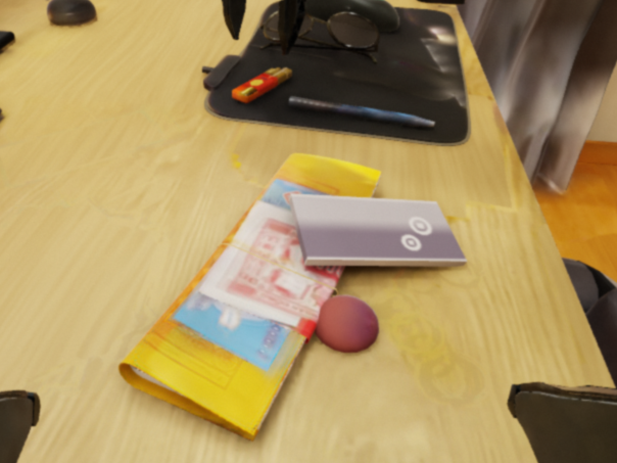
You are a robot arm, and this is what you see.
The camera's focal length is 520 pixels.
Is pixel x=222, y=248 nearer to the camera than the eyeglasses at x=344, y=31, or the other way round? pixel x=222, y=248
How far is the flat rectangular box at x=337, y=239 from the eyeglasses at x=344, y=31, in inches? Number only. 13.4
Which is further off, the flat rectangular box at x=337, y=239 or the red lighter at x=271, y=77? red lighter
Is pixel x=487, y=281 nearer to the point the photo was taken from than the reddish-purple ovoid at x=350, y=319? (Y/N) N
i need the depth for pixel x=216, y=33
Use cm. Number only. 64.9
